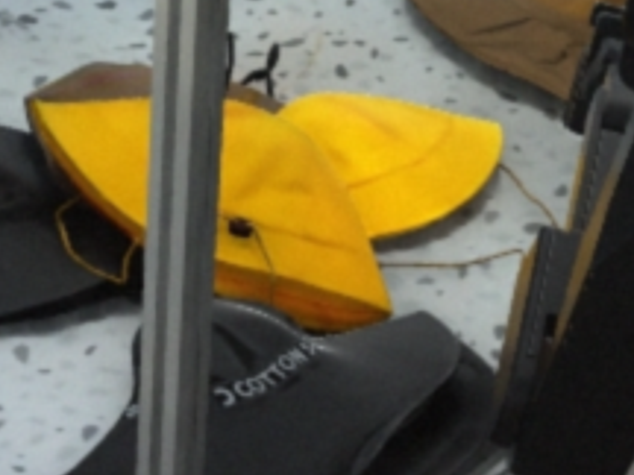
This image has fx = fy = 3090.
Prompt: Can you tell how far the point at (450,107) is from the camera? (Unit: feet)
Response: 8.9

Prompt: Can you tell how far the point at (224,335) is from the camera? (Unit: feet)
Response: 7.6

Prompt: Can you tell how far the point at (488,89) is from the camera? (Unit: feet)
Response: 9.0

